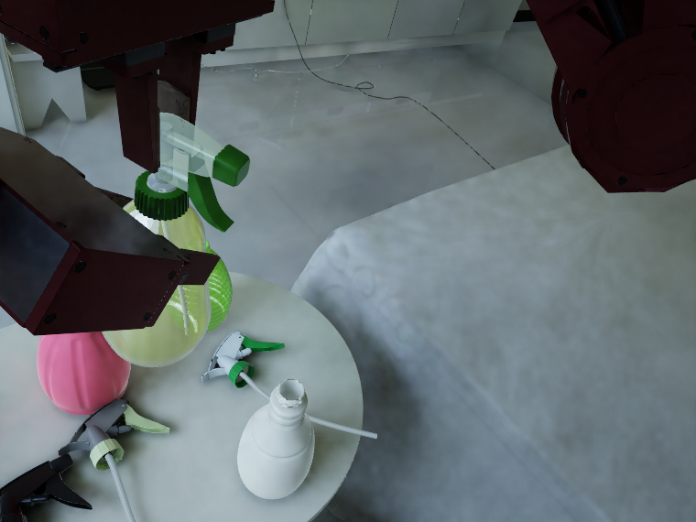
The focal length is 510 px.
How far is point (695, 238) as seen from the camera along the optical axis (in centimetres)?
110.8

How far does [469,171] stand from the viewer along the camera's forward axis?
199.0 centimetres

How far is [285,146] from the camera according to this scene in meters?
1.82

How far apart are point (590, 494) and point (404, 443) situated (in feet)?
0.88

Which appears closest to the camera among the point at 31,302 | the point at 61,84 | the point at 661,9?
the point at 661,9

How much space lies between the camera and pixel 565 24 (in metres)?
0.19

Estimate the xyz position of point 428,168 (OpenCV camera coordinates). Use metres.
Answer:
(0.305, -0.354, 1.938)

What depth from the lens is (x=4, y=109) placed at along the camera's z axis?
1.42 meters

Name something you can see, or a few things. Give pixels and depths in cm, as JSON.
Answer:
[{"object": "white plastic bottle", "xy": [266, 443], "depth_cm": 48.3}]

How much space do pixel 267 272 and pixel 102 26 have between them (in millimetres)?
1162

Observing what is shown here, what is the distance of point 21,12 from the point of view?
192mm

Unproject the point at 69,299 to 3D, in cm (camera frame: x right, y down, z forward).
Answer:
(-11.6, 1.6, 21.1)

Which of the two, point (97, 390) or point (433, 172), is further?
point (433, 172)

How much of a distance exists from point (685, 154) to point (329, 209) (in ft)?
4.69

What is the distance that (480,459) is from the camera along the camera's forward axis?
707mm

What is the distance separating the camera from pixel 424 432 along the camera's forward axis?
2.508ft

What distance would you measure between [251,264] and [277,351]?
0.70 metres

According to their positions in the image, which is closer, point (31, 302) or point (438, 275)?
point (31, 302)
